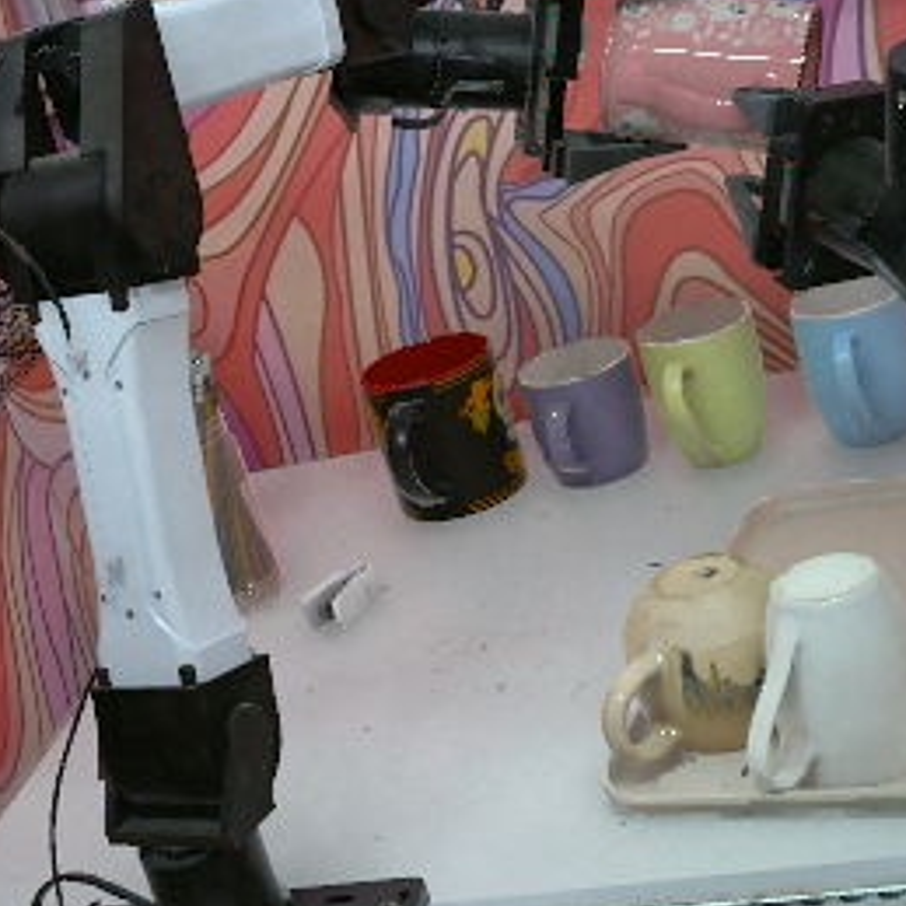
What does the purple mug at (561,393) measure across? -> 0.08 m
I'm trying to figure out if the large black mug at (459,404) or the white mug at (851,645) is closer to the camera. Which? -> the white mug
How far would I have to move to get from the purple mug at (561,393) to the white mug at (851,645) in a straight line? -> 0.51 m
